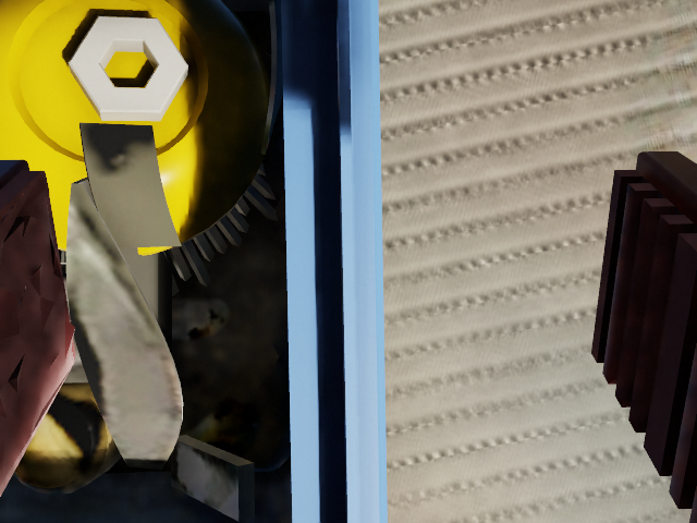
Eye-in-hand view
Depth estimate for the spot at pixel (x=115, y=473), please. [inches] About 8.9 in.
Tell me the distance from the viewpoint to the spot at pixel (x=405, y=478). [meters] It's 0.266 m away.
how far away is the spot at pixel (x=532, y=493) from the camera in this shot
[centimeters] Its depth is about 26.6 cm.
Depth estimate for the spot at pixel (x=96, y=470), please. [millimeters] Approximately 190 mm.
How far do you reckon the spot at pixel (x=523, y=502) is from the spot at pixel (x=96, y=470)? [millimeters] 140 mm or so.
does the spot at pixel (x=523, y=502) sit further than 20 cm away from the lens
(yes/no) yes
